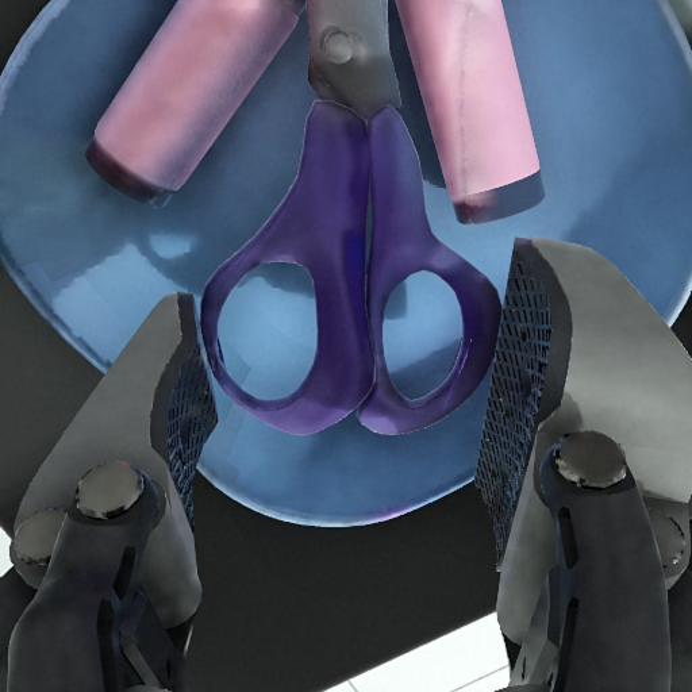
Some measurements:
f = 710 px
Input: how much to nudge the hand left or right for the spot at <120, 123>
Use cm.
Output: left 4.2 centimeters
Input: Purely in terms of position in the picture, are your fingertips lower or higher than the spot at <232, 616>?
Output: higher
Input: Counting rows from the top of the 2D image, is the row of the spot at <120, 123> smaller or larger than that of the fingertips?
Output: smaller
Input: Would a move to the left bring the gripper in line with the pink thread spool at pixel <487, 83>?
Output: nope
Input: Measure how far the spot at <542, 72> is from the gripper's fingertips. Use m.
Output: 0.061 meters
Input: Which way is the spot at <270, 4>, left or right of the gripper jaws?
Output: left
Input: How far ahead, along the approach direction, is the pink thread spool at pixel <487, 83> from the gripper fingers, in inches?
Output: 0.9 inches
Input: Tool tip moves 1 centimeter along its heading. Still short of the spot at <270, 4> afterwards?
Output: yep
